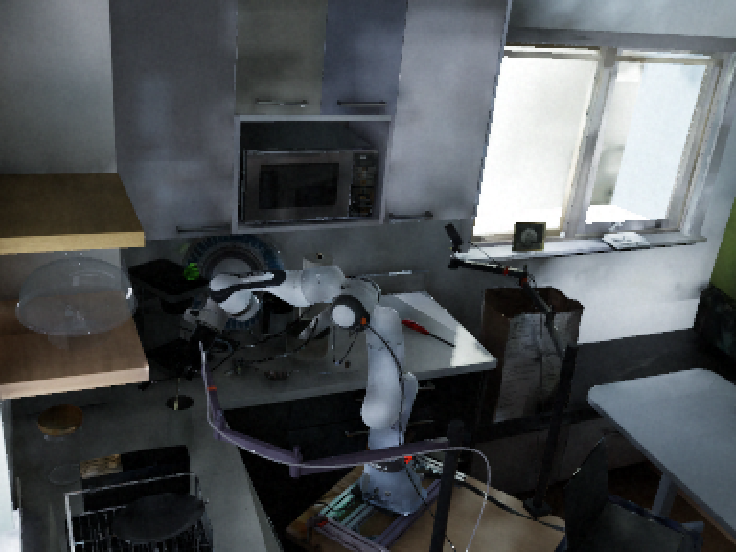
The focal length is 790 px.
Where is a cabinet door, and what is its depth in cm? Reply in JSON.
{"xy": [273, 83], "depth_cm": 257.4}
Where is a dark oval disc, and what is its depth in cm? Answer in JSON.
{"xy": [173, 510], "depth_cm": 200.3}
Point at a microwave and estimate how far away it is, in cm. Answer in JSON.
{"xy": [313, 173], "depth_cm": 278.0}
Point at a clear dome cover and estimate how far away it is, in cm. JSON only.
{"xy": [98, 290], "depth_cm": 182.5}
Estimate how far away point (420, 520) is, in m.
2.494
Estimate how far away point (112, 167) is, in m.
2.054
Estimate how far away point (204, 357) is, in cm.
201.6
